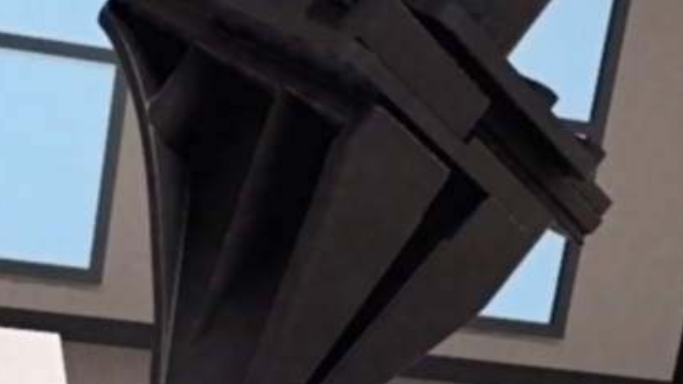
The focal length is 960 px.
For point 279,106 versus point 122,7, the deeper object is point 122,7.
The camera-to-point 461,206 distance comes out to 7 in.
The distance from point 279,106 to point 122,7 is 3 in.
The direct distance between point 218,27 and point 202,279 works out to 2 in.
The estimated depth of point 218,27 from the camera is 7 in.
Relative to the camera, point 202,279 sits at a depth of 7 in.
